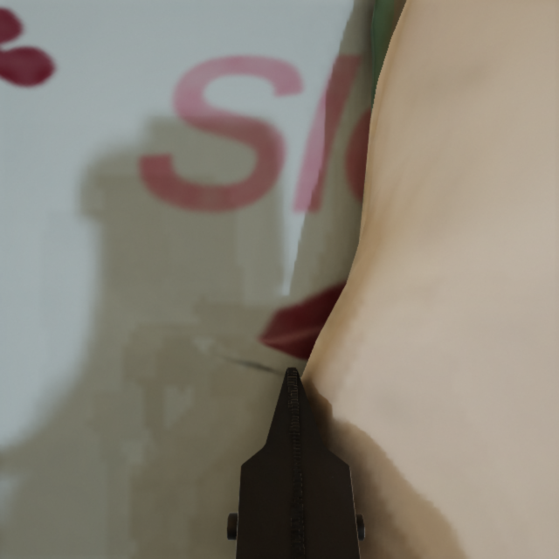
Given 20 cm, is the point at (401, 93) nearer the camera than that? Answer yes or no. Yes
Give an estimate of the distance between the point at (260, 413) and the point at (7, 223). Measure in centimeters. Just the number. 12.0
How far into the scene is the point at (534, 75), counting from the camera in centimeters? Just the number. 9.5
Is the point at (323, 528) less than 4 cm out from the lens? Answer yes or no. No
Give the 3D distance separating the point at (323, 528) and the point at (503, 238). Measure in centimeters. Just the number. 6.9
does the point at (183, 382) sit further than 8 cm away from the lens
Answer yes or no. Yes
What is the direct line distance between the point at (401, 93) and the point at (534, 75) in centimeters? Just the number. 3.3
